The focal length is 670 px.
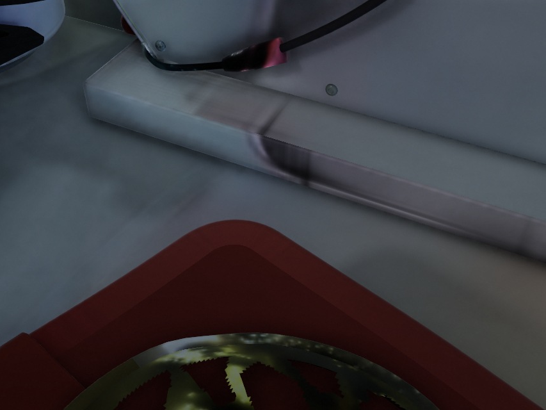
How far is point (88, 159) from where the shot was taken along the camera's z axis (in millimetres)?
298

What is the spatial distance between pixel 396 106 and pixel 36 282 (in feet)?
0.520

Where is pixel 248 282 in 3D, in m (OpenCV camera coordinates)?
(-0.006, 0.019, 0.163)

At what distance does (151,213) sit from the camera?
0.273 metres

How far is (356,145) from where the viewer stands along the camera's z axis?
0.906 feet

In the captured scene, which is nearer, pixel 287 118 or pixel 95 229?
pixel 95 229

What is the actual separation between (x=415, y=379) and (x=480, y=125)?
0.153 metres

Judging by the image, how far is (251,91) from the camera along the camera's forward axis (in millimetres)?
305

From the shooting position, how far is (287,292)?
16.1 centimetres

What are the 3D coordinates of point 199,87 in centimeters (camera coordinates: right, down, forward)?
(-3.4, -5.3, 30.7)

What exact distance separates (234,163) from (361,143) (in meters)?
0.058

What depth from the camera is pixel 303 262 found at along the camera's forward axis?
0.168 meters

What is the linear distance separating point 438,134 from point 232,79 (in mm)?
97

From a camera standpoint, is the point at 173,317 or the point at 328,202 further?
the point at 328,202

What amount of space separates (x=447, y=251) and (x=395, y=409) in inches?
5.16

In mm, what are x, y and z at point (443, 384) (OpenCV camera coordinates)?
(36, 38, 143)

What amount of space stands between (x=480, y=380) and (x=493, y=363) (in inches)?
3.34

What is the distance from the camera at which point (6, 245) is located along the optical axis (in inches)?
10.18

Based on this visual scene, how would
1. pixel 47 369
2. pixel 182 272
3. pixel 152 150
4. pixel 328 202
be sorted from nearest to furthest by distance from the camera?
1. pixel 47 369
2. pixel 182 272
3. pixel 328 202
4. pixel 152 150

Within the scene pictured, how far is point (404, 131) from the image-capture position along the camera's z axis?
284 mm

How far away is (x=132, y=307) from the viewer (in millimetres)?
156

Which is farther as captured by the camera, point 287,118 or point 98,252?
point 287,118

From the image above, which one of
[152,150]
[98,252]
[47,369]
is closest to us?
[47,369]
